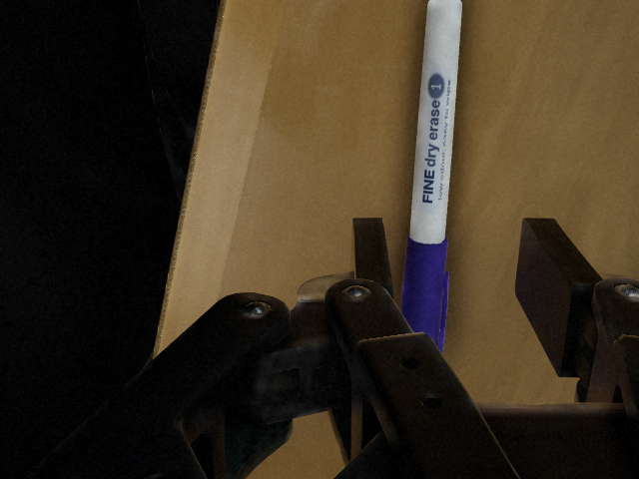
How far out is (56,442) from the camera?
315 millimetres

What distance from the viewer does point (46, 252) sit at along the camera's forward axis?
0.350 metres

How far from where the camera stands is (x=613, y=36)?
0.692ft

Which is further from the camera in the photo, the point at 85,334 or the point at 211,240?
the point at 85,334

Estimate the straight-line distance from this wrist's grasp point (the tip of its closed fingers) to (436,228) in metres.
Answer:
0.052

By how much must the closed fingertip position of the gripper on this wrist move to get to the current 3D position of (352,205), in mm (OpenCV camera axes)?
(-21, -15, 62)

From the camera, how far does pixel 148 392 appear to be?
99 millimetres

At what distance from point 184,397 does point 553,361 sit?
84 millimetres

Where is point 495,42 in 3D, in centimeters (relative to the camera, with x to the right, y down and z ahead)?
(5.4, -6.1, 21.2)

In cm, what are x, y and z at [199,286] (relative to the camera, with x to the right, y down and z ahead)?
(-4.3, 1.7, 24.9)

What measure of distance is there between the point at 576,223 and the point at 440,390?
0.537 ft

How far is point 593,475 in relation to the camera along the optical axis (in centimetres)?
8.6

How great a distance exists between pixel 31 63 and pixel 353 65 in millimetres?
210

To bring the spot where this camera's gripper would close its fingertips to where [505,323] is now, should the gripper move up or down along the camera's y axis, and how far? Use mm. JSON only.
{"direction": "down", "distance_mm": 28}

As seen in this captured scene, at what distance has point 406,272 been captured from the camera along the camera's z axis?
233mm

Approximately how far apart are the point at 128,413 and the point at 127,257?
0.308 m

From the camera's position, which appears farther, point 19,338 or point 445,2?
point 19,338

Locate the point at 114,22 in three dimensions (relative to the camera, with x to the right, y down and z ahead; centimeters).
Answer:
(-10.4, -11.1, 35.1)

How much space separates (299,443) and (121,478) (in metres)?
0.202

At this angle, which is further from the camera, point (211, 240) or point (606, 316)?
point (211, 240)

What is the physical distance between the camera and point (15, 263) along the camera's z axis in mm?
329

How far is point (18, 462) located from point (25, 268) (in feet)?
0.299

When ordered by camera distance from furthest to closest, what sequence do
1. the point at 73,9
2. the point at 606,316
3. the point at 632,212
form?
the point at 73,9 → the point at 632,212 → the point at 606,316

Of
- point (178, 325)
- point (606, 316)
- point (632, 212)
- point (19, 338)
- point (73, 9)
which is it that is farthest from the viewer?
point (73, 9)

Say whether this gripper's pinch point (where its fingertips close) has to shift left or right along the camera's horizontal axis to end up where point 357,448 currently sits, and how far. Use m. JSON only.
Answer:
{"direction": "left", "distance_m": 0.026}

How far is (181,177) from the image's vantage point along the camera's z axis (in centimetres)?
108.0

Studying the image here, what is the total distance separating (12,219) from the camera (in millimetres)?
338
